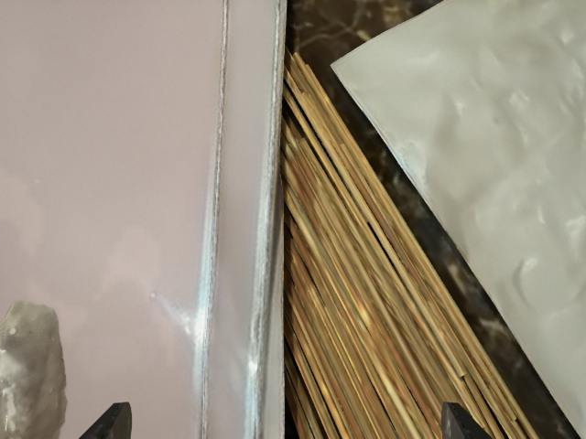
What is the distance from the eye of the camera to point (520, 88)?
1.056 ft

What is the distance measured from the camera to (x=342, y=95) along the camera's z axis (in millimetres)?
327

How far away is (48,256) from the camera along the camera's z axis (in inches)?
10.77

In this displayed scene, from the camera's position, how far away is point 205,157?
286mm

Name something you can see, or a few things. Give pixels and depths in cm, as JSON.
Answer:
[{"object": "bamboo stick", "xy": [325, 361], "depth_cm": 28.5}]

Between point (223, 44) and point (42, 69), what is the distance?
0.277 ft

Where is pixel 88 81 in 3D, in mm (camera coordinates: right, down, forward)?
(-94, -63, 301)

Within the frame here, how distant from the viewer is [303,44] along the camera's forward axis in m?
0.334

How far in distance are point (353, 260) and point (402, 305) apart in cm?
2.9

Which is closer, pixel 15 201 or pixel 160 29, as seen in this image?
pixel 15 201

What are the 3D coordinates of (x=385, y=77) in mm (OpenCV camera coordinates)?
(46, -70, 323)

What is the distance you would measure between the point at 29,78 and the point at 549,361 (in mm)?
267

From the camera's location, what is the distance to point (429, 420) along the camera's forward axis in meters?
0.279

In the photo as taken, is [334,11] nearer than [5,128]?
No

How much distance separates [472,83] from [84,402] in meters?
0.230

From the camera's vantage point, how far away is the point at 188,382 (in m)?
0.257

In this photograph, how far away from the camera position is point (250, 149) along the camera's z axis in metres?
0.292
